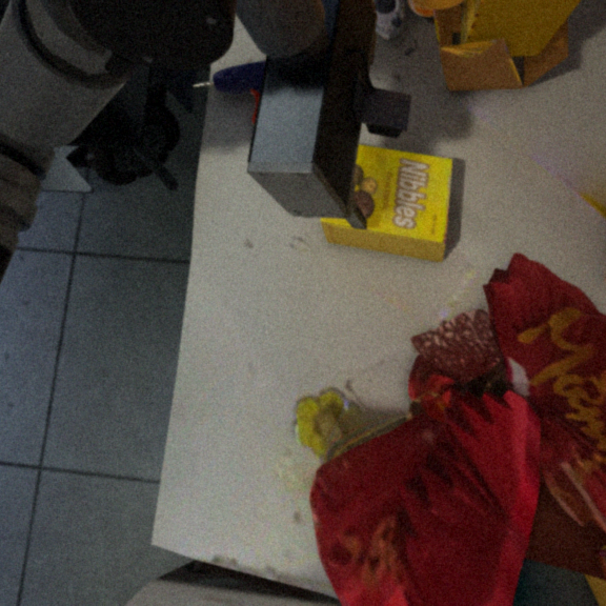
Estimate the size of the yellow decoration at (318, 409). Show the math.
Actual size ~ 5.4 cm
Endpoints: (304, 442), (326, 392)
Size in pixels = sqrt((326 - 304)**2 + (442 - 392)**2) = 55 px
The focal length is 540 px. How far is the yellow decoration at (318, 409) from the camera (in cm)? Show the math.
Distance from the camera = focal length * actual size / size in pixels = 540 * 5.4 / 55 = 53.0 cm
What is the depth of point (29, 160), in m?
0.388
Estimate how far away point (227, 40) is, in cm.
18.9
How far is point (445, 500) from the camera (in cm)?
43.5
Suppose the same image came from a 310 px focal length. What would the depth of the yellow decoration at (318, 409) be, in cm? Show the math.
Distance from the camera = focal length * actual size / size in pixels = 310 * 5.4 / 55 = 30.4 cm
